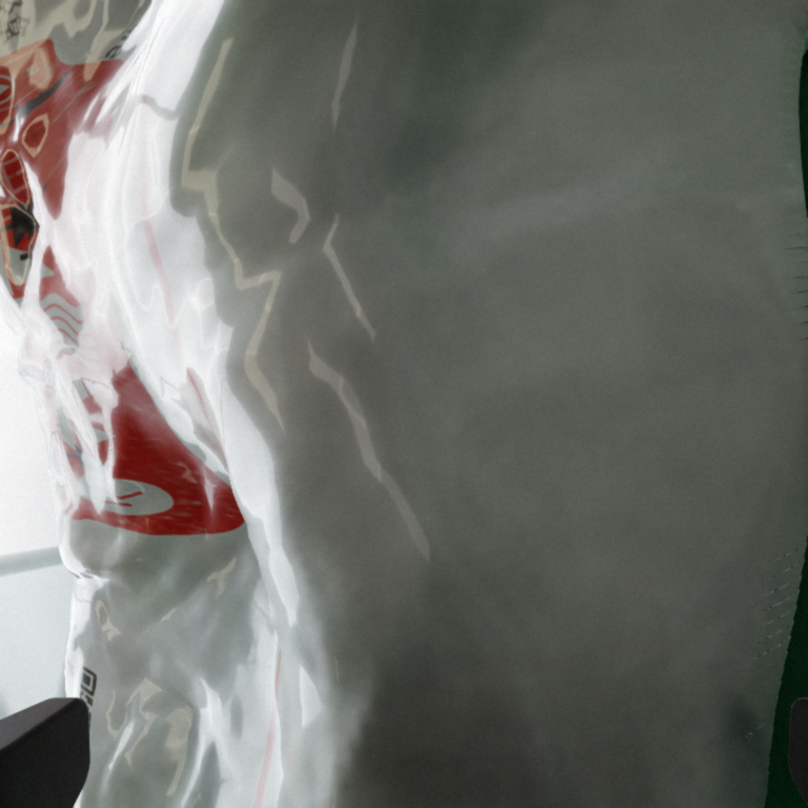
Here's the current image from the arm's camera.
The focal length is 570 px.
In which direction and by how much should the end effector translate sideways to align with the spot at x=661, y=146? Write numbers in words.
thirty-five millimetres right

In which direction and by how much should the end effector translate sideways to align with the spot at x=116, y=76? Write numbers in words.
sixty-two millimetres left

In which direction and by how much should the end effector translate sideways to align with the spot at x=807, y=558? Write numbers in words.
seventy-four millimetres right

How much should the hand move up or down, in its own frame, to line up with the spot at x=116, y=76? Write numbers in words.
one hundred four millimetres up

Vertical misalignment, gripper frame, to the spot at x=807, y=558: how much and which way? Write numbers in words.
nine millimetres up

